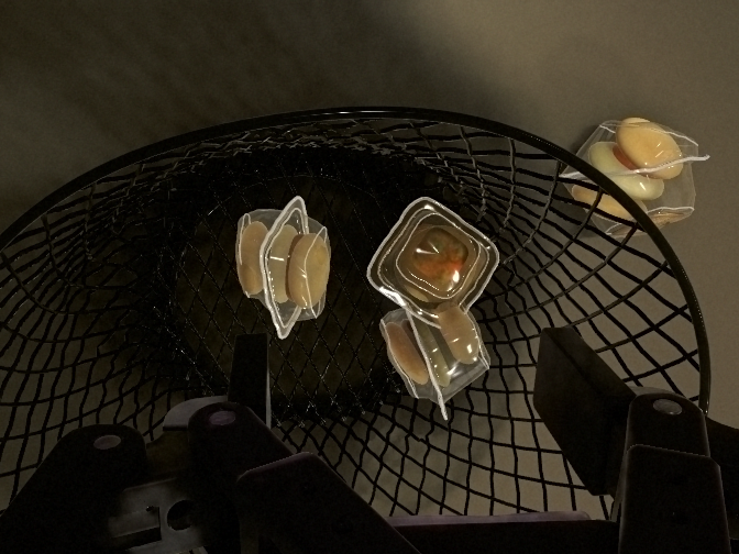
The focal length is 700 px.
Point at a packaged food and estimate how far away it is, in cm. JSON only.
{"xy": [437, 278], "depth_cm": 23.4}
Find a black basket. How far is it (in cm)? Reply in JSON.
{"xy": [483, 124], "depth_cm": 14.1}
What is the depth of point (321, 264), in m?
0.241
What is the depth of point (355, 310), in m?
0.271
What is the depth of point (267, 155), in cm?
24.6
